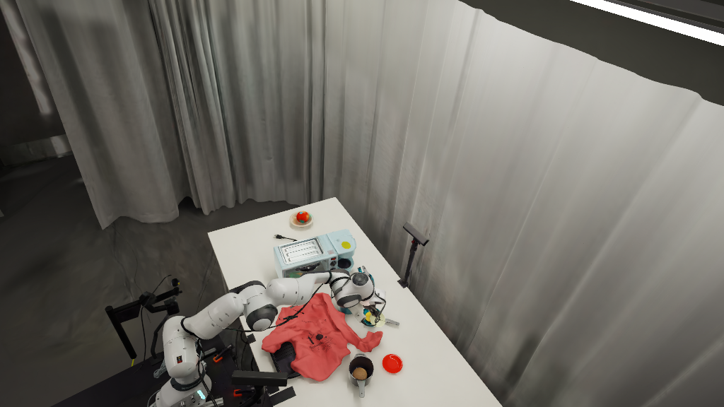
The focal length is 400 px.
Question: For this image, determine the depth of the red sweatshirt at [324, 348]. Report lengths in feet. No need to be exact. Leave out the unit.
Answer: 6

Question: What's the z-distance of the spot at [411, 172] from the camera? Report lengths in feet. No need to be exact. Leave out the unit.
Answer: 8

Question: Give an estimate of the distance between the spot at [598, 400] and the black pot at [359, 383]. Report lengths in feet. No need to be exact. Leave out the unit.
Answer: 3

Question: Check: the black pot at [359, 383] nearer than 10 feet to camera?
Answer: Yes

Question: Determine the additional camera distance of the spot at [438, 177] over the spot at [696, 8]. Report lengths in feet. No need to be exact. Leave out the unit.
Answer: 4

